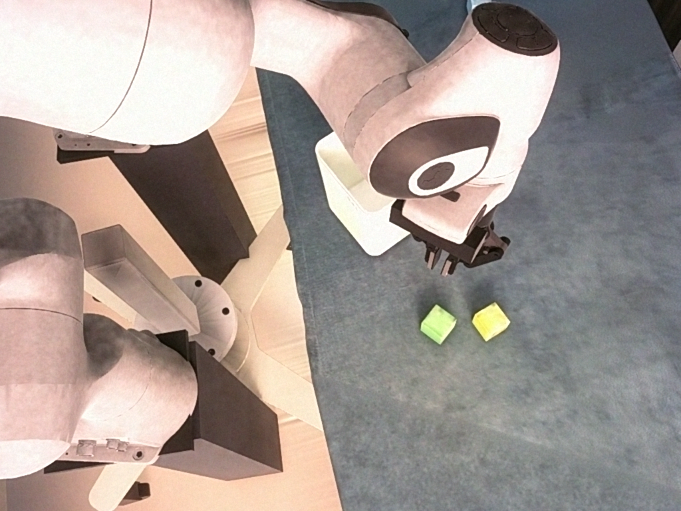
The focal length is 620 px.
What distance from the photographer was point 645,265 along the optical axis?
2.945 ft

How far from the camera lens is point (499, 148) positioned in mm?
519

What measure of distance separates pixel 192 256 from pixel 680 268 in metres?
1.03

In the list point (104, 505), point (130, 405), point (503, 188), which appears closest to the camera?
point (503, 188)

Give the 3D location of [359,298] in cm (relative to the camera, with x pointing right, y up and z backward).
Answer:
(2.8, -6.3, -90.9)

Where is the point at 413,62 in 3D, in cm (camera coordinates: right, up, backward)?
(5.8, 15.3, -48.7)

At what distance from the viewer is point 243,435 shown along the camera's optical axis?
3.687ft

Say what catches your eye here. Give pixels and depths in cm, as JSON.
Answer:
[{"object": "green cube", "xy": [443, 321], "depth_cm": 85.0}, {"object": "yellow cube", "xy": [495, 319], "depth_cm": 84.7}]

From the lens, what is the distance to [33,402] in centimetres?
50.0

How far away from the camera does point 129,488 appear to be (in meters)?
1.36

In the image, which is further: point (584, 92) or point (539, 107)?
point (584, 92)

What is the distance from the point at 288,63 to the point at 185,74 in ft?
0.67

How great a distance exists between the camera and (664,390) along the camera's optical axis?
82.8 cm

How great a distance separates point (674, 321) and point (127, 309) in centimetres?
118.2

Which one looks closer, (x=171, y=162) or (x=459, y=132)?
(x=459, y=132)

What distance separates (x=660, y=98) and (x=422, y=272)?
496 mm

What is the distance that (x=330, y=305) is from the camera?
35.77 inches

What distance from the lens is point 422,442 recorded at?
825 mm
